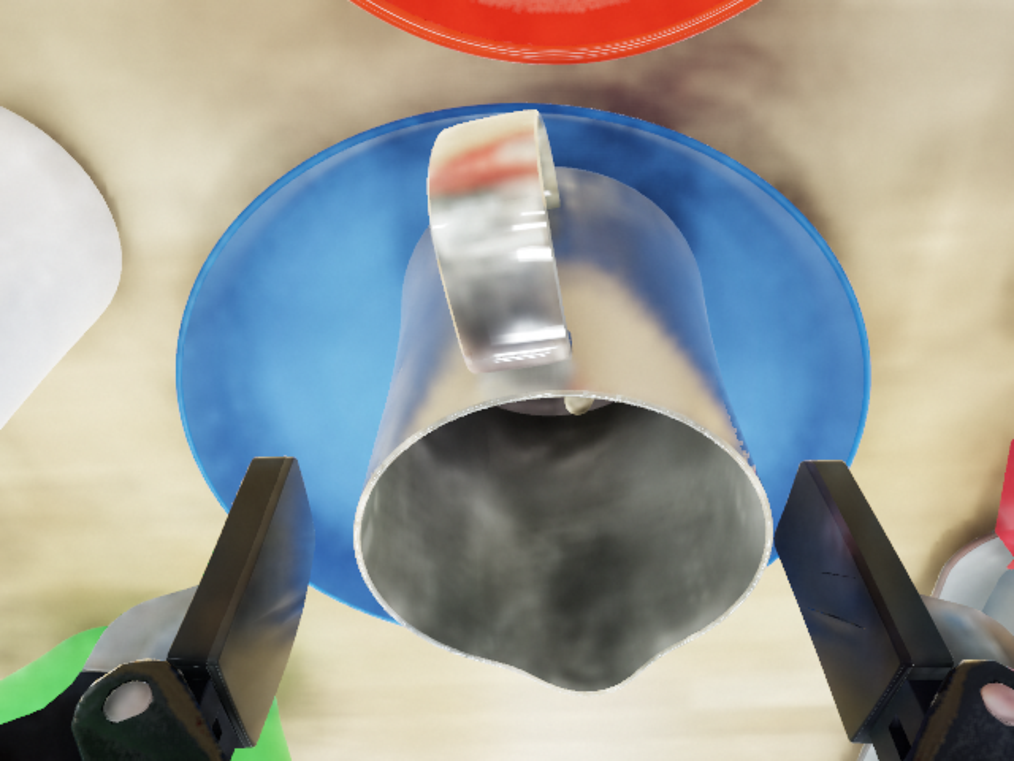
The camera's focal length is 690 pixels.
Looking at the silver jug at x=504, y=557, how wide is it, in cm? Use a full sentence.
A grasp on the silver jug at x=504, y=557 requires a jaw opening of about 6.0 centimetres.

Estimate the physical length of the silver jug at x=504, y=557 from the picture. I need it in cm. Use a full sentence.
Tip to tip, the silver jug at x=504, y=557 measures about 10.5 centimetres.

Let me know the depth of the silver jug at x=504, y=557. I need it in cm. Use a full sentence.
Relative to the camera, the silver jug at x=504, y=557 sits at a depth of 15.4 centimetres.

